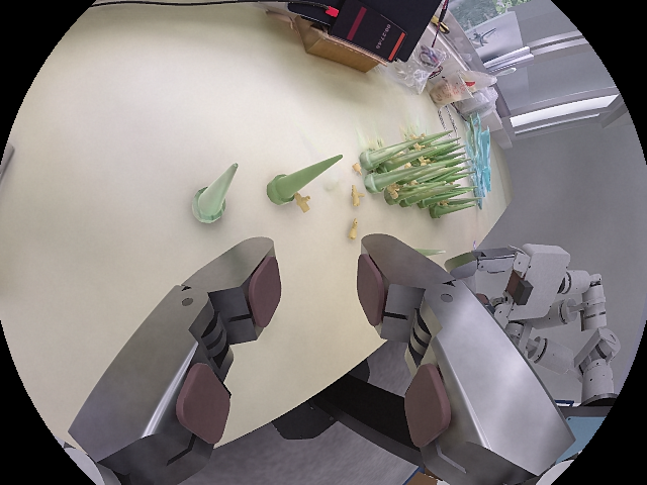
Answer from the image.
Input: camera to the green cone seen at (206,212) distance pls
Give it in cm. Round it.
Output: ~17 cm
Input: How far from the cardboard box seen at (313,35) is the green cone seen at (206,212)? Give it in cm. Round it.
Output: ~32 cm
Input: Tell me the distance from the viewpoint to the spot at pixel (148,426). Give it in cm. Round it.
Output: ~3 cm
Input: Depth of the spot at pixel (338,22) from the viewer? Give it in cm. Round it.
Output: ~22 cm
Input: Does the camera see the cardboard box seen at (313,35) at a greater distance than the spot at pixel (522,283)? Write 1 for yes and 0 for no.
Output: 0
Input: does the spot at pixel (250,253) exceed 7 cm in distance from the camera
Write 1 for yes and 0 for no.
Output: 1
Input: Compared with the spot at pixel (327,407), is the spot at pixel (263,434) closer to the camera? Write 1 for yes and 0 for no.
Output: 0
